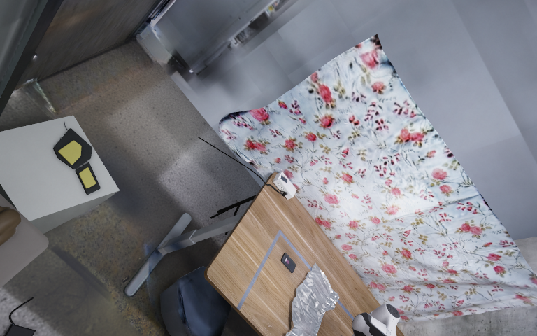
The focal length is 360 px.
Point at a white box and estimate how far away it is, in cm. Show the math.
Position in the image: (52, 192)
Opposite edges: (20, 127), (75, 216)
Size in the image = √((75 − 20)² + (216 − 127)²) = 105 px
True size ≈ 49.9 cm
Depth = focal length × true size / size in the image = 360 × 49.9 / 105 = 171.1 cm
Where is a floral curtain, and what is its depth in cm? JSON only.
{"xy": [435, 212], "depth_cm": 177.7}
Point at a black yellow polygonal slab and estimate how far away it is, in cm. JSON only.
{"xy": [72, 153], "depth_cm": 179.7}
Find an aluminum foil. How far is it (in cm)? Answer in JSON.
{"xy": [324, 299], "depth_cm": 191.7}
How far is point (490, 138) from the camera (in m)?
2.137
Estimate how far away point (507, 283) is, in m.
1.845
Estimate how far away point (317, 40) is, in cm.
220.8
